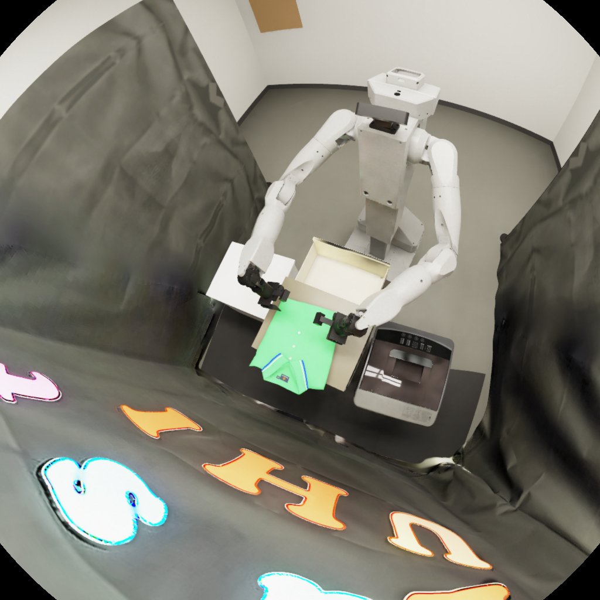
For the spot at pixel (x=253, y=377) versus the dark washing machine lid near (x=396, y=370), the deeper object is the spot at pixel (x=253, y=377).
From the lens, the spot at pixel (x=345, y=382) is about 1.03 metres away.
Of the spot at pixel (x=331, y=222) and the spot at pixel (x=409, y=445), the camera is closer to the spot at pixel (x=409, y=445).
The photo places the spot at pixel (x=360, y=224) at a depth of 1.89 metres.
